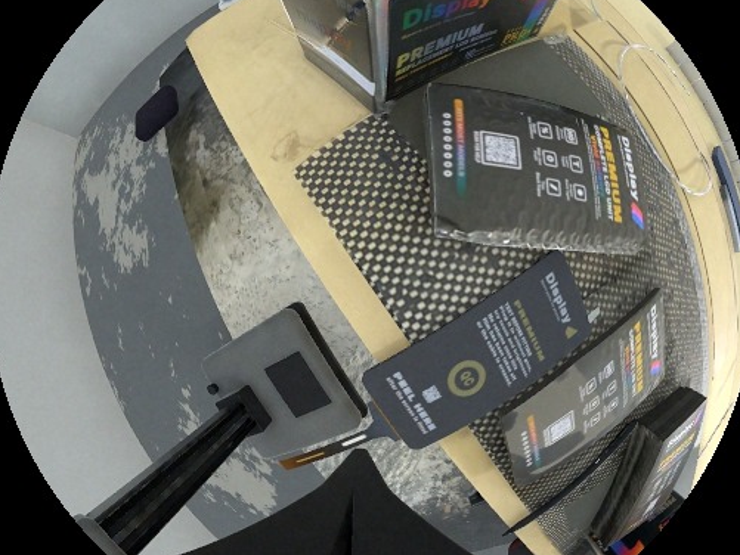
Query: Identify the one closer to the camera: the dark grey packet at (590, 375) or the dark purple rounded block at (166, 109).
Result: I'd say the dark grey packet.
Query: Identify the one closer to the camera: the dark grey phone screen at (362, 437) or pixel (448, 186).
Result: I'd say pixel (448, 186).
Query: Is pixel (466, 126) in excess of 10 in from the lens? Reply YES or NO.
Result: NO.
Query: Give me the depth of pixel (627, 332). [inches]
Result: Roughly 5.3 in from the viewpoint.
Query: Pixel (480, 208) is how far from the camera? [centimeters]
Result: It's about 12.6 cm away.
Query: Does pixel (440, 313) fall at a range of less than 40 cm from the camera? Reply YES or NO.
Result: YES.
